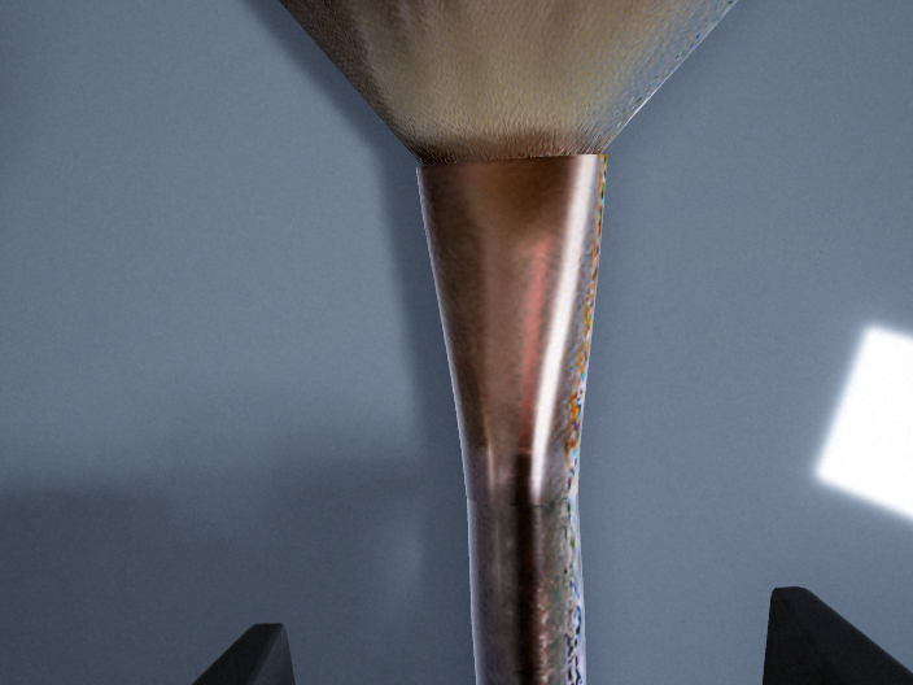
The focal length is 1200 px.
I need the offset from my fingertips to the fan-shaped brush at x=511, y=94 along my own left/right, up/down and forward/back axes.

Left 0.0 inches, up 1.5 inches, forward 2.1 inches

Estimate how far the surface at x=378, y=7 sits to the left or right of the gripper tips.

Left 0.6 inches

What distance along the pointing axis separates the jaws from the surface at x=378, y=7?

2.2 inches

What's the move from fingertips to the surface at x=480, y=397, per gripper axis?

Left 0.2 inches, up 0.1 inches, forward 1.6 inches

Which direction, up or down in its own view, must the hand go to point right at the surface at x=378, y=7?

Up

